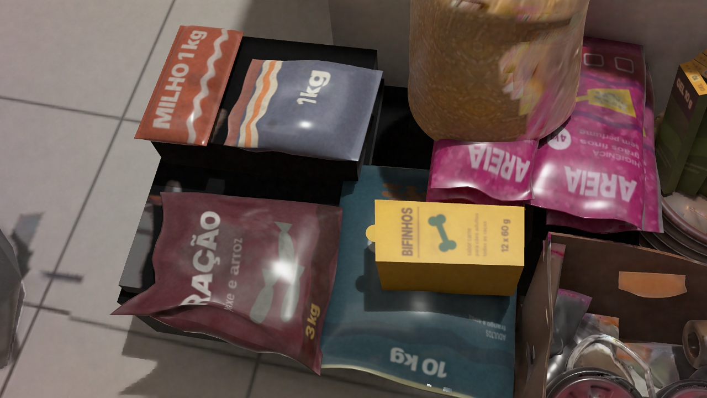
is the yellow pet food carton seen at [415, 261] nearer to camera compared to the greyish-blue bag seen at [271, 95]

Yes.

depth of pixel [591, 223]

Approximately 95.8 centimetres.

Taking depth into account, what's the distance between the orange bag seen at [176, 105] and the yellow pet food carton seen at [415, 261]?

Approximately 45.9 centimetres.

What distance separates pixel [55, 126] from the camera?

Approximately 147.3 centimetres.

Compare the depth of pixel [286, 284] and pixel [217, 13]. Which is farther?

Pixel [217, 13].

